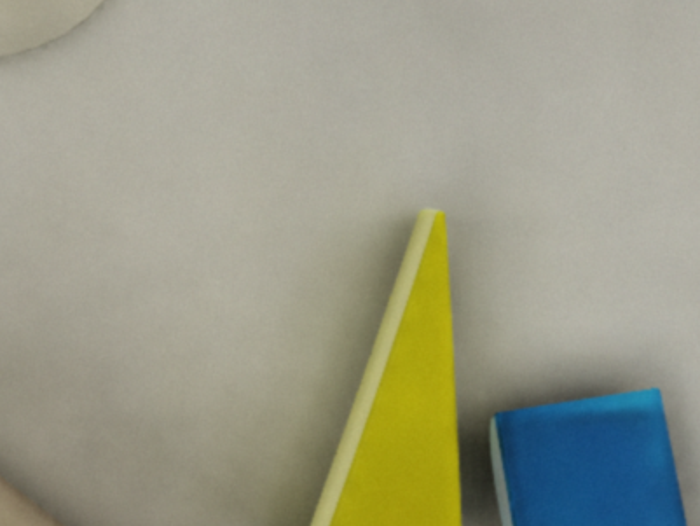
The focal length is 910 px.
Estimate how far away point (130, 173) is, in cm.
16.2
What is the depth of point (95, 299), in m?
0.16
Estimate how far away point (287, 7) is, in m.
0.16
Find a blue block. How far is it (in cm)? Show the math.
Location: (594, 497)
Edges: (499, 505), (677, 475)
Apparent size = √((677 − 499)² + (505 − 475)²) = 181 px
True size ≈ 3.0 cm
Distance from the camera = focal length × true size ÷ apparent size = 910 × 3.0 ÷ 181 = 15.1 cm
